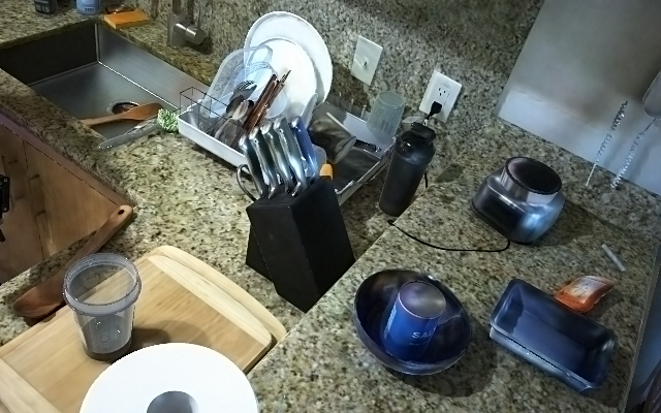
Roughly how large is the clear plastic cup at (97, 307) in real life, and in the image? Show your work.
Real span ≈ 16.8 cm
Edge pixels: (88, 357), (108, 253)
Span in the image = sqrt((108 - 88)^2 + (357 - 253)^2) = 106 px
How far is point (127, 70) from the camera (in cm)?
179.8
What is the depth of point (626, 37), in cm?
112.5
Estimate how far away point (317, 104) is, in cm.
143.0
